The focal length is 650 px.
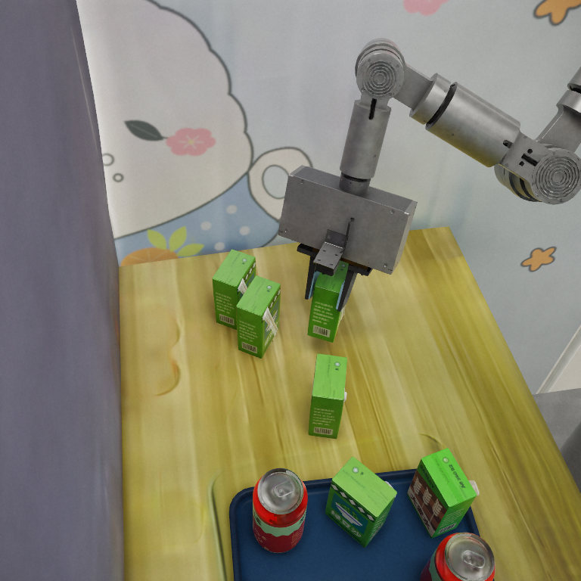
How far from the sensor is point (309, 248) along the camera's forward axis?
32.25 inches

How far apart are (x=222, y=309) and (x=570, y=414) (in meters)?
0.77

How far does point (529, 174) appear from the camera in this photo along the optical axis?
2.513 ft

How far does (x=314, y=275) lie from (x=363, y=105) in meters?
0.23

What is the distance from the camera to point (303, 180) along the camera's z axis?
770mm

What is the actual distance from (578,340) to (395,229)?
0.99 metres

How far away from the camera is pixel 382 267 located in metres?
0.78

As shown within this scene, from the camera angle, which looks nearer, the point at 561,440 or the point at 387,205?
the point at 387,205

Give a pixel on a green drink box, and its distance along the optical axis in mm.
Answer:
(443, 508), 715 mm

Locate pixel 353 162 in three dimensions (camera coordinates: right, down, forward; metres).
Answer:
(0.072, -0.146, 0.737)

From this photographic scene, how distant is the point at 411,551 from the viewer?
0.77 metres

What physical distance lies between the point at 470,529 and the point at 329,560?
177 millimetres

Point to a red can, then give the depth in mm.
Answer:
(274,510), 686 mm

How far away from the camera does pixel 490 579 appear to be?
65.8cm

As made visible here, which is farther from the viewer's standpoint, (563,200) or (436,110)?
(563,200)

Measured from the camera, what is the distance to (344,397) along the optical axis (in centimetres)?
79.8

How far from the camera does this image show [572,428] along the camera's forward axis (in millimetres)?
1268

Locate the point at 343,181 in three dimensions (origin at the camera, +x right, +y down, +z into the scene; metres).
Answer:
(0.062, -0.128, 0.758)

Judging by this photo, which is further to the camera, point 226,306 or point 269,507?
point 226,306
